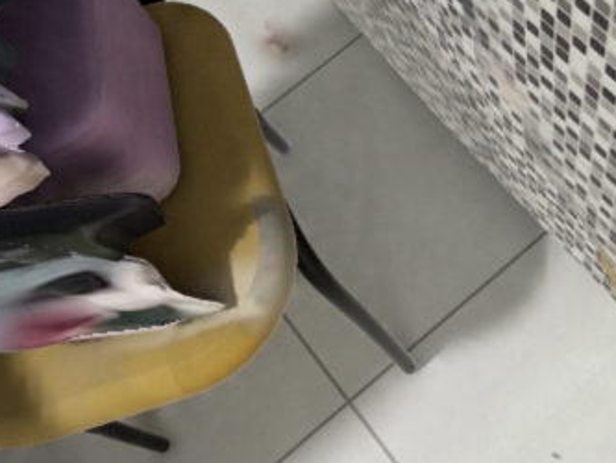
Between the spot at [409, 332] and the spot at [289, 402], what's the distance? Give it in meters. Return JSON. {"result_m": 0.188}
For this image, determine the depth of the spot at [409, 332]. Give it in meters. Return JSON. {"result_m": 1.101}
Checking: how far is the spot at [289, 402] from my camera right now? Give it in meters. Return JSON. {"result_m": 1.118}
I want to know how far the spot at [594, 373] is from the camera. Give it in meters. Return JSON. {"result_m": 1.013}
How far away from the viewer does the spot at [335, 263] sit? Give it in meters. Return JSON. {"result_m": 1.165}
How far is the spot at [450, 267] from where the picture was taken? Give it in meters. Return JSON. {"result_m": 1.114}
